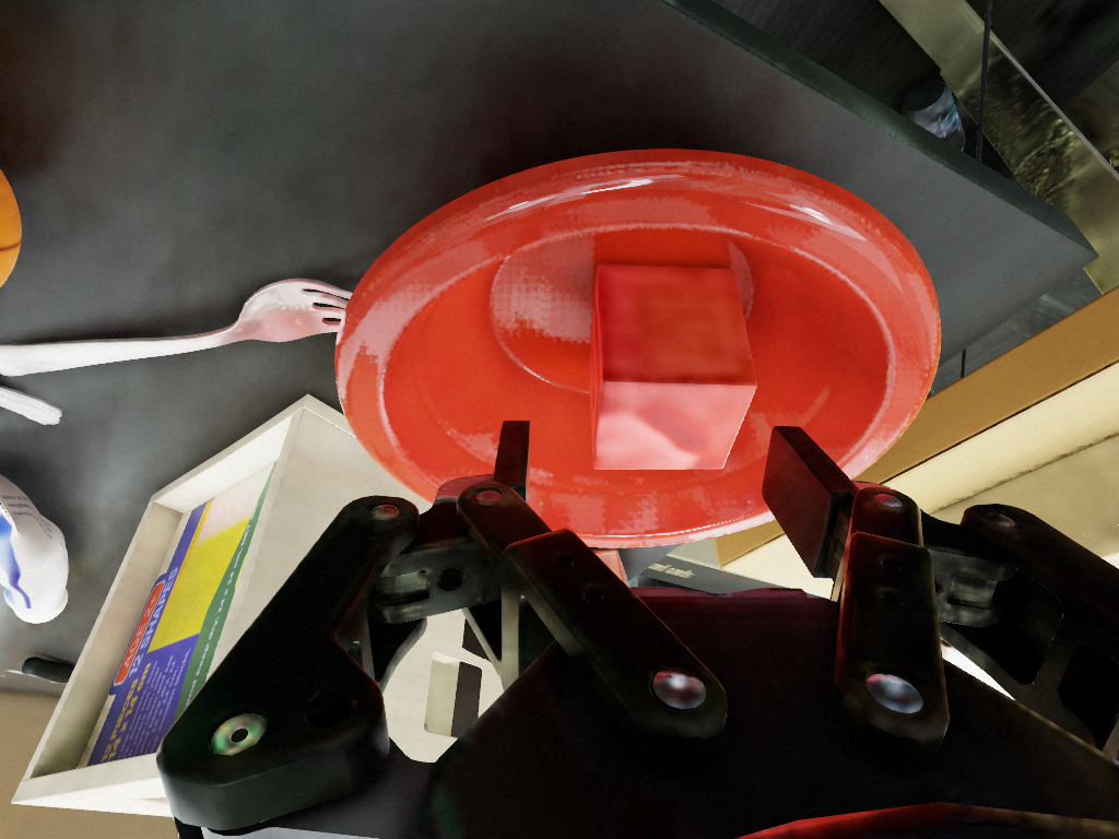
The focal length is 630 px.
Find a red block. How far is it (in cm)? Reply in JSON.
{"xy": [692, 347], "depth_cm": 19.1}
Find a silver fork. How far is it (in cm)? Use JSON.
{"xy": [271, 304], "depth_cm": 22.1}
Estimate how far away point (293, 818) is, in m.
0.071
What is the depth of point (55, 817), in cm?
62.8
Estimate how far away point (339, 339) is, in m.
0.169
